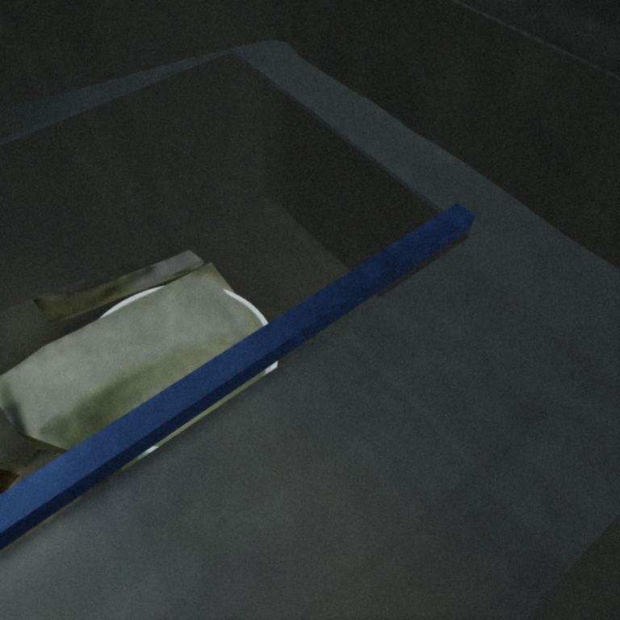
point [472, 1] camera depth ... 30 centimeters
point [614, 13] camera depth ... 25 centimeters
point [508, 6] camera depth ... 29 centimeters
